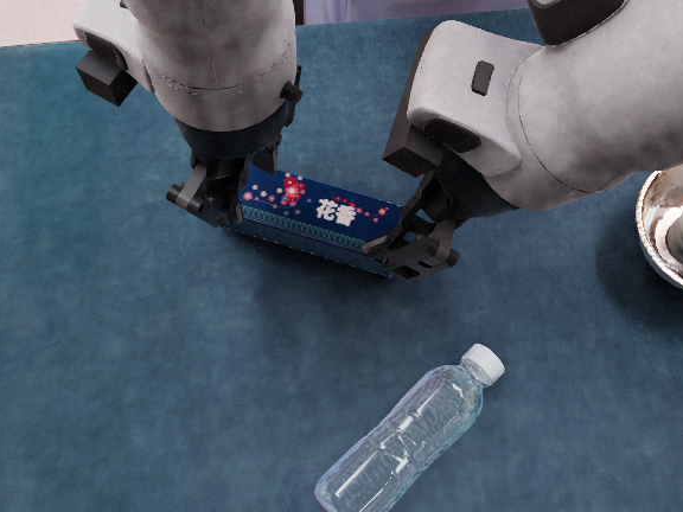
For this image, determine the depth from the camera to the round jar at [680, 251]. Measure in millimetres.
704 millimeters

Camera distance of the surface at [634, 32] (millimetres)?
373 millimeters

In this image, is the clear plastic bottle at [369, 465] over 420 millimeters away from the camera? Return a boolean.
true

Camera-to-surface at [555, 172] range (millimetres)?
440 millimeters

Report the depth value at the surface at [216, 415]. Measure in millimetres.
660 millimeters

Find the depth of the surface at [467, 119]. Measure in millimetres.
445 millimeters

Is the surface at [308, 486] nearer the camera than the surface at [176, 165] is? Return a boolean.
true

